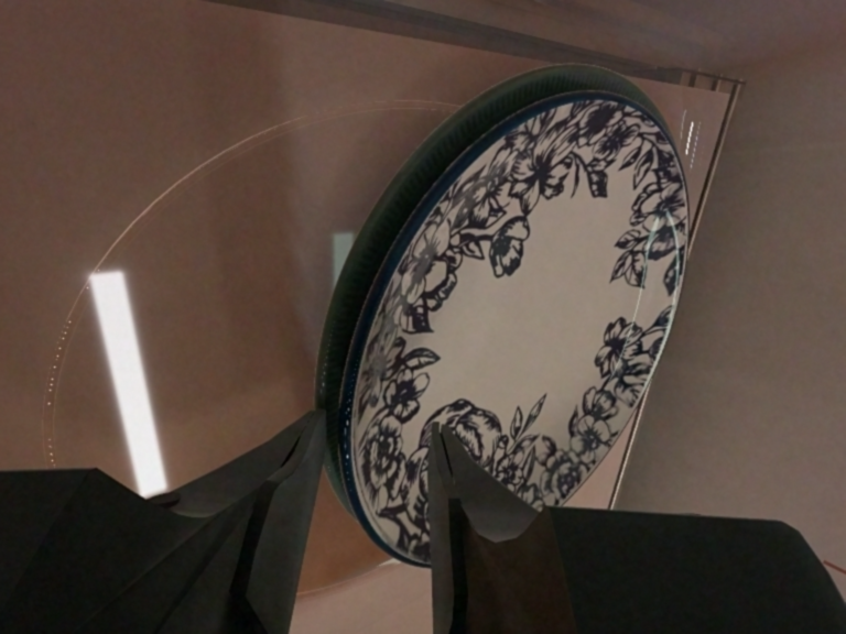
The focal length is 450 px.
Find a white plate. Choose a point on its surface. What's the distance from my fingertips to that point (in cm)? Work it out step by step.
Where the fingertips would meet: at (380, 412), depth ≈ 14.3 cm
White plate: at (572, 281), depth ≈ 21.6 cm
Ahead = object depth - fingertip depth = 21.6 - 14.3 = 7.3 cm
Right of the fingertips ≈ 8.5 cm
Down from the fingertips ≈ -4.7 cm
Distance = √(ahead² + right² + down²) = √(7.3² + 8.5² + (-4.7)²) = 12.2 cm
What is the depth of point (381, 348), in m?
0.14
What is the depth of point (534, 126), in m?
0.15
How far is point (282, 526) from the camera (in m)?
0.09
